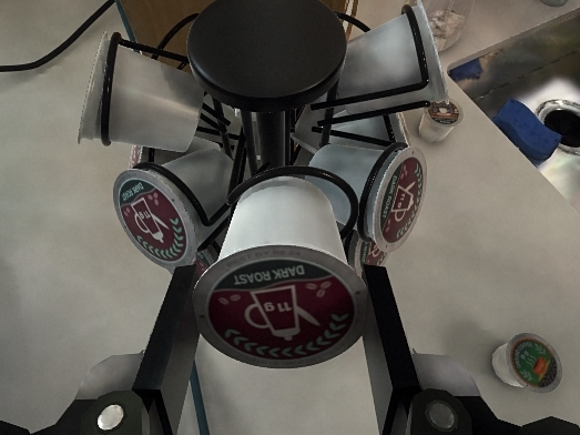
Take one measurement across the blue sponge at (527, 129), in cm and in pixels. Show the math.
True size ≈ 6.7 cm
Opposite edges: (516, 144), (537, 117)
Size in the image = sqrt((537 - 516)^2 + (144 - 117)^2) = 34 px
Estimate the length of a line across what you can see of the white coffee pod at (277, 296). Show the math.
True size ≈ 5.5 cm
Opposite edges: (237, 204), (307, 366)
Size in the image = sqrt((307 - 237)^2 + (366 - 204)^2) = 176 px
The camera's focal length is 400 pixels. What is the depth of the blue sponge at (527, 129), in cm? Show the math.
Depth = focal length * true size / size in the image = 400 * 6.7 / 34 = 78.8 cm
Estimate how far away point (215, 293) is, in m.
0.108
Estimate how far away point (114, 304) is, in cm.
43.7
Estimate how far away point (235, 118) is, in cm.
27.7
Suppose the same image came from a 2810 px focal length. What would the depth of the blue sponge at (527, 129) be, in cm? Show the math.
Depth = focal length * true size / size in the image = 2810 * 6.7 / 34 = 553.7 cm
